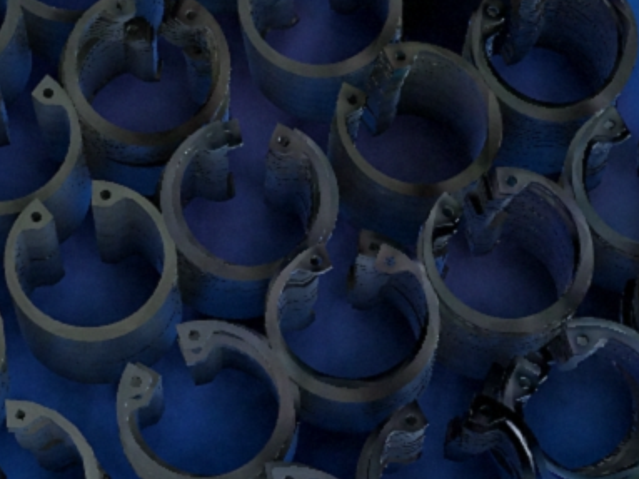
Is the point at 524,266 out past 60 in from the camera? Reply YES or NO.
NO
For this image, is the point at 603,351 less than 50 in away from the camera? Reply YES or NO.
YES
Let me know the depth of the point at 45,84. (Unit: inches)
The point at 45,84 appears at a camera distance of 24.2 in.
How distant is the point at 271,29 from the point at 45,84? (Unit: inches)
A straight line from the point at 45,84 to the point at 271,29 would be 2.7 in long.
